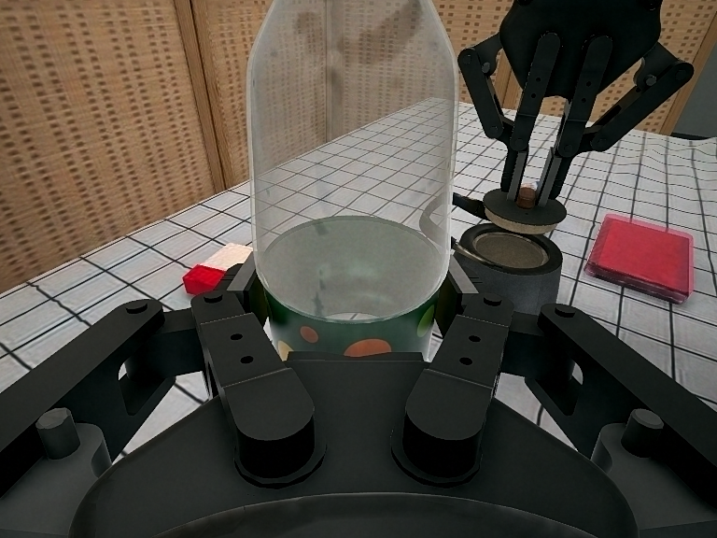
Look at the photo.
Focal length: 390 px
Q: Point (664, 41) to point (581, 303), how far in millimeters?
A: 1071 mm
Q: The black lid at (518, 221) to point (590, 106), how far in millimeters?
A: 80 mm
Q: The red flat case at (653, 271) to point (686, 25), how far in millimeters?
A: 1030 mm
